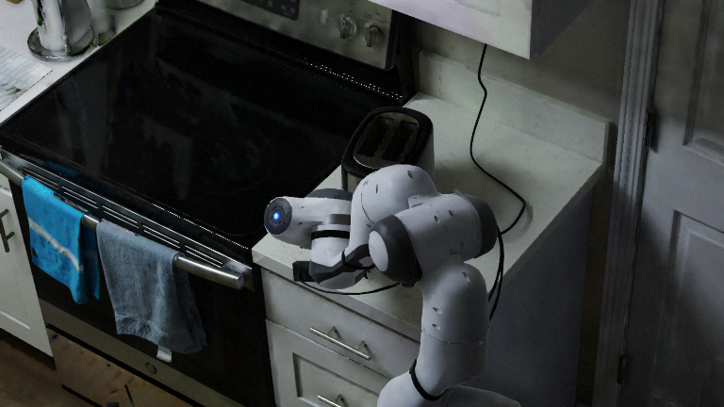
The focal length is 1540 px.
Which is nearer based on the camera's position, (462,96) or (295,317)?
(295,317)

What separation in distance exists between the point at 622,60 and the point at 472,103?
1.404 feet

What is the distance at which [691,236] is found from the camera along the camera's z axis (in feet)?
11.12

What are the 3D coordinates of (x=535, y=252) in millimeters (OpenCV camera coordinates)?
(376, 105, 3334)

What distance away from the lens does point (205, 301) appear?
3471 millimetres

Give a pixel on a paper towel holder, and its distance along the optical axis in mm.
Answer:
(73, 55), 3744 mm

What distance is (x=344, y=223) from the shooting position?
9.292 ft

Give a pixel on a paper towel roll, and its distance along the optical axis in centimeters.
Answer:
(55, 32), 372.3 centimeters

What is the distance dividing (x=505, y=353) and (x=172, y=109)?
0.96 metres

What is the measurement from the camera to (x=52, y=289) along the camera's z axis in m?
3.87

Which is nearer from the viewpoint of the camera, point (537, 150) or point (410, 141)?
point (410, 141)

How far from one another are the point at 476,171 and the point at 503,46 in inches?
20.64

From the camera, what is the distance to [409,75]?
3.57 meters

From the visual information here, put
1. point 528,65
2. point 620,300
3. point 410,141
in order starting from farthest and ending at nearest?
1. point 620,300
2. point 528,65
3. point 410,141

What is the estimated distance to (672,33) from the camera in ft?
10.19

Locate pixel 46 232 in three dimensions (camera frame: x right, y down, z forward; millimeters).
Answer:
(-732, 67, 3578)

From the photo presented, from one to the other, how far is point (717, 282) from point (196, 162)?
1190mm

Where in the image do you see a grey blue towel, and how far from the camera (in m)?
[140, 303], 3.494 m

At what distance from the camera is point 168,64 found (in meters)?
3.73

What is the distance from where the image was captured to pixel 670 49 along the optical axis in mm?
3131

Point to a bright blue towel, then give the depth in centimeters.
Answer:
[56, 219], 351.1 centimeters
